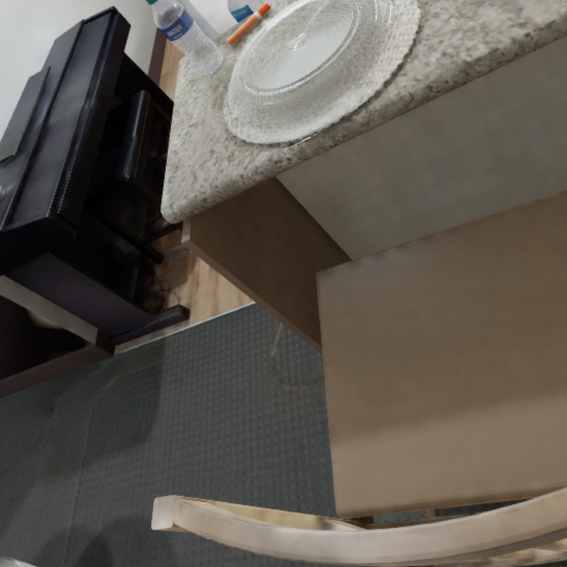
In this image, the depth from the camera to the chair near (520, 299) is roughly 33.9 inches.
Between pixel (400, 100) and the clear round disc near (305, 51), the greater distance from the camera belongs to the clear round disc near (305, 51).
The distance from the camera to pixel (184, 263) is 94.6 inches.
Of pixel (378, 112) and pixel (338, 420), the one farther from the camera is pixel (338, 420).
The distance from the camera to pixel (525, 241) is 35.2 inches.
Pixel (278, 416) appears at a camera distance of 70.9 inches.
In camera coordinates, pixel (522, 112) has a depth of 48.1 inches.
